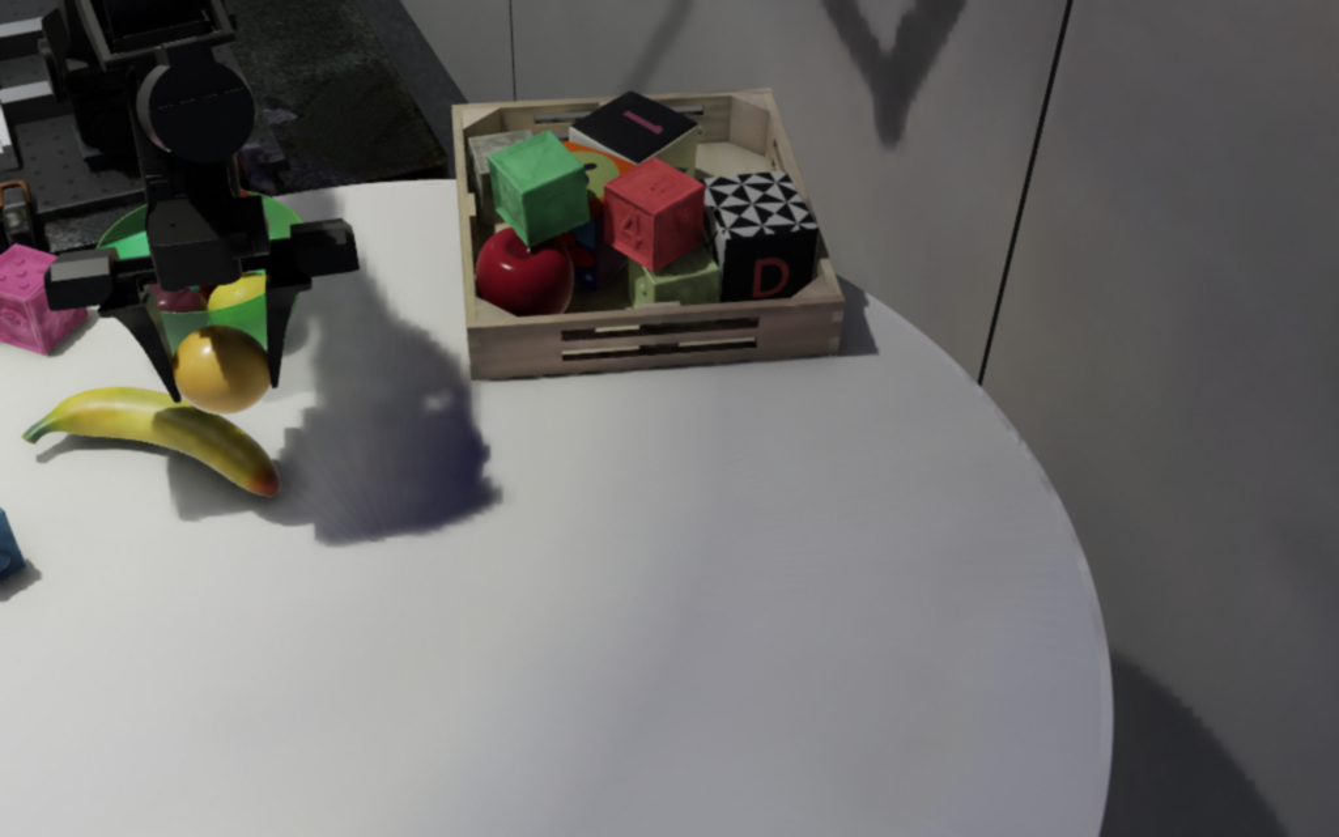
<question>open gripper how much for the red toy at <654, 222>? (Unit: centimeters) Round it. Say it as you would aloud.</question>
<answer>Seven centimetres.</answer>
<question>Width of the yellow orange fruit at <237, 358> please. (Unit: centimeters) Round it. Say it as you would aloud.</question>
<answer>Six centimetres.</answer>
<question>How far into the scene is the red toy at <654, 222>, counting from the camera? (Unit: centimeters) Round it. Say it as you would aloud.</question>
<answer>One hundred nine centimetres.</answer>
